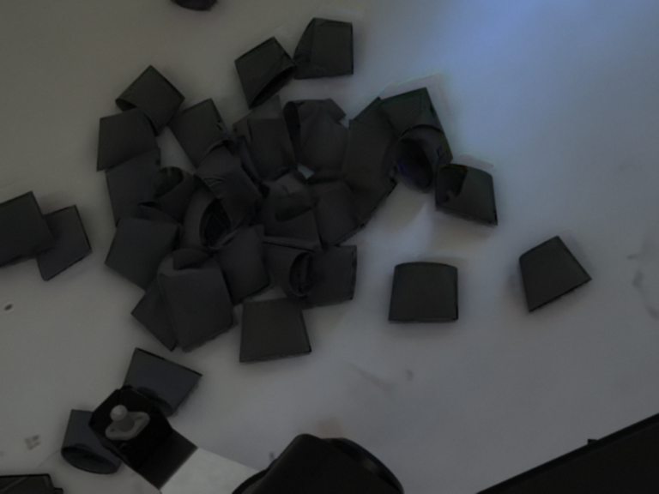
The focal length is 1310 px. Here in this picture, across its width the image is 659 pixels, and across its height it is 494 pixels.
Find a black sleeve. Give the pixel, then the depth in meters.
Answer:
(438,290), 0.799 meters

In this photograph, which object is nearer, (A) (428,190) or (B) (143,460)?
(B) (143,460)

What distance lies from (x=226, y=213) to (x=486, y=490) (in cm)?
40.4

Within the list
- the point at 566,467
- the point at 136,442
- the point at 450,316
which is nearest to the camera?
the point at 566,467

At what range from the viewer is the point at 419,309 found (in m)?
0.799

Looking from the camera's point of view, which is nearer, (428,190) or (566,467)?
(566,467)

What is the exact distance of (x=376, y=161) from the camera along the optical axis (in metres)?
0.848

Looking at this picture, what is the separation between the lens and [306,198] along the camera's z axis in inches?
32.77

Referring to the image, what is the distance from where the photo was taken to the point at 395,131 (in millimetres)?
864

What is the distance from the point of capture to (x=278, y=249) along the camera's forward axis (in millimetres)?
820

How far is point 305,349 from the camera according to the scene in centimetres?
79.3

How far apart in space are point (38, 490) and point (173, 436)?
8.07 inches

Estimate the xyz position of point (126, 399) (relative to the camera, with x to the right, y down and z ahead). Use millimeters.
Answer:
(-90, 67, 580)

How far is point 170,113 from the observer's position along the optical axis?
87.9 cm

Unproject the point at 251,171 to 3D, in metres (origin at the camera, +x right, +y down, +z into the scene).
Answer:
(-0.051, -0.049, 0.858)

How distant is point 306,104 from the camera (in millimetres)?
860

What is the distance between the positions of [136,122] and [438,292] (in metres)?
0.234

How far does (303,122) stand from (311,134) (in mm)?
11
